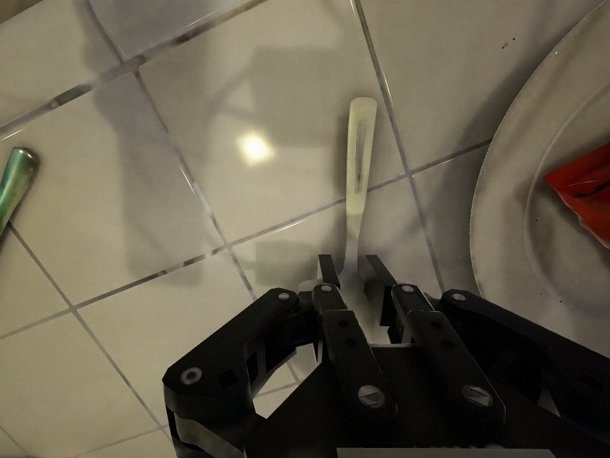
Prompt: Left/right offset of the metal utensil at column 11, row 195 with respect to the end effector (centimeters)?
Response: 18.7 cm left

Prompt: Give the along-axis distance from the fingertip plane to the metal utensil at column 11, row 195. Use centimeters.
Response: 0.5 cm

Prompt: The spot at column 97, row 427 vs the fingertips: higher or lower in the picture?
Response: lower

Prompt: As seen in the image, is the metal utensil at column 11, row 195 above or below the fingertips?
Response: above

